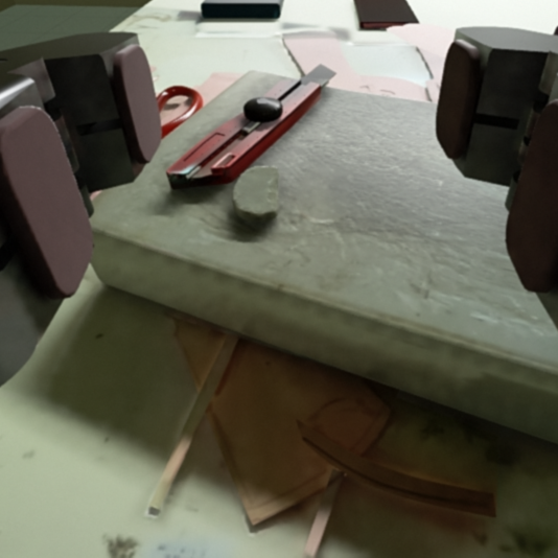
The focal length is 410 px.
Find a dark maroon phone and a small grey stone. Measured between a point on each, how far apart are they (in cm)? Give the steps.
Dark maroon phone: at (382, 8), depth ≈ 58.0 cm
Small grey stone: at (262, 204), depth ≈ 19.3 cm
Offset across the image ≈ 34.8 cm
Depth offset = 58.0 − 19.3 = 38.7 cm
Total distance = √(offset across the image² + depth offset²) = √(34.8² + 38.7²) = 52.0 cm
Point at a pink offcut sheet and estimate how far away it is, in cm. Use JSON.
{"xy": [432, 33], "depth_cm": 37.1}
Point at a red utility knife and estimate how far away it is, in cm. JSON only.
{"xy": [222, 158], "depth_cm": 21.3}
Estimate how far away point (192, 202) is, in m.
0.206
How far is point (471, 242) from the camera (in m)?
0.182
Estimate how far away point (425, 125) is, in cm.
26.4
